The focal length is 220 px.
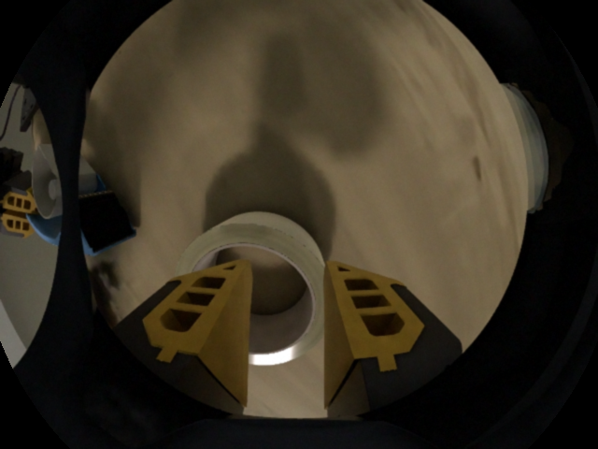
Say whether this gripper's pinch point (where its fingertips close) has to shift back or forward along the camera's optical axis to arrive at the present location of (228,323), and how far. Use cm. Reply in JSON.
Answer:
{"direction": "back", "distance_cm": 4.1}

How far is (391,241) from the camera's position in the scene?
0.168 m

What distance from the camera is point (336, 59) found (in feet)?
0.462

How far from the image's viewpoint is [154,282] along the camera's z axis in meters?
0.173

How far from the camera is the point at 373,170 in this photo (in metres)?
0.158

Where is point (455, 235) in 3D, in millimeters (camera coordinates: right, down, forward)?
(144, 10, 168)

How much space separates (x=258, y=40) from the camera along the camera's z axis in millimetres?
136

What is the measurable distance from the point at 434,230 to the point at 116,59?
0.365 metres

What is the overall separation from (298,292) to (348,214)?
74 millimetres

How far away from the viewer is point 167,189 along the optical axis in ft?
0.520

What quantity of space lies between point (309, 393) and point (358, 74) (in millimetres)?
318

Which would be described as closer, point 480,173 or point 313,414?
point 480,173

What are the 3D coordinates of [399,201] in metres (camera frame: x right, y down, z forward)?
(0.080, -0.018, 0.162)

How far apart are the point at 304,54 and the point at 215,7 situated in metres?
0.111

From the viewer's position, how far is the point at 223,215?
163 millimetres

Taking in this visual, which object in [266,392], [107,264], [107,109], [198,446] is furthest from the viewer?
[266,392]

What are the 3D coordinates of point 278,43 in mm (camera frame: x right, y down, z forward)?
(-16, -147, 137)

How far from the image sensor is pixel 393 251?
169 mm

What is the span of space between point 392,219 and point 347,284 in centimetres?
10.7

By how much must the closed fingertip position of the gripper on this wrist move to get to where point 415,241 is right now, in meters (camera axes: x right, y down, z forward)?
(0.103, -0.005, 0.069)

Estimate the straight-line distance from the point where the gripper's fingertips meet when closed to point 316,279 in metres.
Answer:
0.028

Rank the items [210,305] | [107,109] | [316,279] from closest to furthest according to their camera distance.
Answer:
[210,305] < [316,279] < [107,109]

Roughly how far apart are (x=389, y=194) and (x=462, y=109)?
11.7cm

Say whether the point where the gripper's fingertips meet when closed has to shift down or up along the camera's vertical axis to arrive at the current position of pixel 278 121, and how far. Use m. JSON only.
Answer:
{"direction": "up", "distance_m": 0.096}

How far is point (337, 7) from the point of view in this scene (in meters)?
0.129

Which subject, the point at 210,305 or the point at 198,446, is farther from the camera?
the point at 210,305

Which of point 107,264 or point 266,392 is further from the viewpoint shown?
point 266,392
